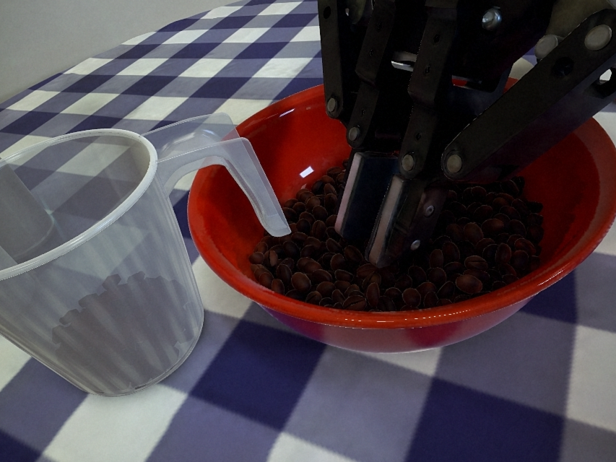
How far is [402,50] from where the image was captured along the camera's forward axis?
0.527 feet

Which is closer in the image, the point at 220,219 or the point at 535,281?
the point at 535,281

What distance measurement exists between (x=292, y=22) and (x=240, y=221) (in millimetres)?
372

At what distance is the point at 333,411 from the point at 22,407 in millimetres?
135

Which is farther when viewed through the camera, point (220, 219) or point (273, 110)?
point (273, 110)

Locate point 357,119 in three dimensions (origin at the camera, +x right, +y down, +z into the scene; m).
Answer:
(0.019, -0.044, 0.180)

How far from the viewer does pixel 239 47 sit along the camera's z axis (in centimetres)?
48.2

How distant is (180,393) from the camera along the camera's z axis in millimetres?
185

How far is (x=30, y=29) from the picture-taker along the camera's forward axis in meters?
0.611

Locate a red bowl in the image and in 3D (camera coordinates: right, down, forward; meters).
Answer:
(581,201), at (0.096, -0.010, 0.163)

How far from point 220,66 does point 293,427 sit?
0.378 meters

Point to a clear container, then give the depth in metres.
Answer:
(94, 232), 0.131 metres

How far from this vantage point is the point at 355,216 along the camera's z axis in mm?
191

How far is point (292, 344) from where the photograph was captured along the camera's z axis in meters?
0.194

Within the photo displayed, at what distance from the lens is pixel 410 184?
16.6 centimetres

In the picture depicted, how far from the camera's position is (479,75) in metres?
0.149

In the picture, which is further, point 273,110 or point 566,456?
point 273,110

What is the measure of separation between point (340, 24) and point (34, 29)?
0.606 m

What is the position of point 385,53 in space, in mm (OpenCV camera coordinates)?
(27, -62, 161)
